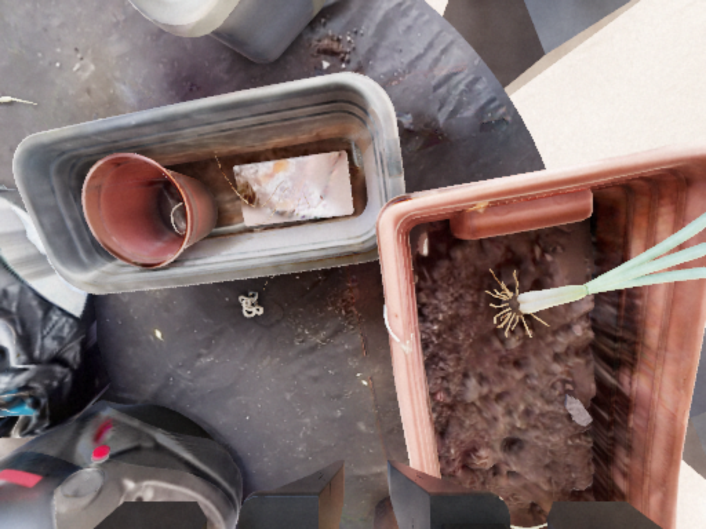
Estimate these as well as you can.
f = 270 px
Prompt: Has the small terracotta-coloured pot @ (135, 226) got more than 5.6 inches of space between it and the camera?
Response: yes

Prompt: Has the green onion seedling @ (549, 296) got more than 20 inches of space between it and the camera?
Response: no

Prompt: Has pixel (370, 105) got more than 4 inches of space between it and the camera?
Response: yes

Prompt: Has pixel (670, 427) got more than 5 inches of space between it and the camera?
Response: yes

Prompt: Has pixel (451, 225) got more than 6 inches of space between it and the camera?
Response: yes

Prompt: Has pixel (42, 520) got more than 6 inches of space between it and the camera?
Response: yes

